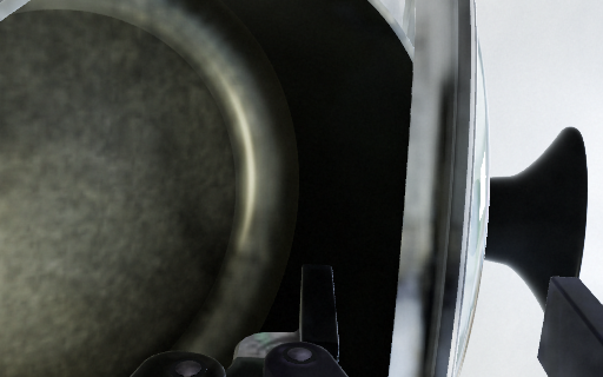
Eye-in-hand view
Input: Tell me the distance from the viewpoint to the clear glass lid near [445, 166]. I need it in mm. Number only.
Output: 157
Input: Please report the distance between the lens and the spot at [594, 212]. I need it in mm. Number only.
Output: 496
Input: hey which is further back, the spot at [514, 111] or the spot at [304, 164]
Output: spot at [514, 111]
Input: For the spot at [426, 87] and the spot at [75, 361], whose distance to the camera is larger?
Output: spot at [75, 361]
